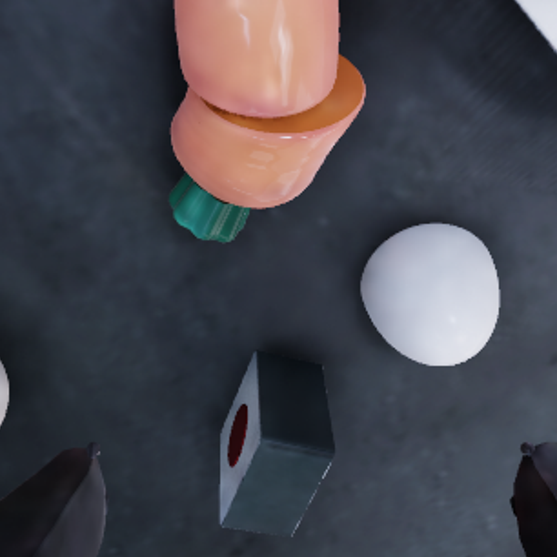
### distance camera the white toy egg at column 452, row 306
Roughly 18.8 cm from the viewpoint.

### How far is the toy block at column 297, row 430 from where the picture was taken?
It's 20.4 cm away.

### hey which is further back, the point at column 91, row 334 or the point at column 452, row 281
The point at column 91, row 334, by depth.

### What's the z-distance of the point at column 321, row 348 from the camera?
I'd estimate 22.9 cm.

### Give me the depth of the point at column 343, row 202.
I'd estimate 20.1 cm.

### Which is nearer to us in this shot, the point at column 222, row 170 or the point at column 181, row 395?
Going with the point at column 222, row 170.

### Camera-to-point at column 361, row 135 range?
Its depth is about 19.0 cm.

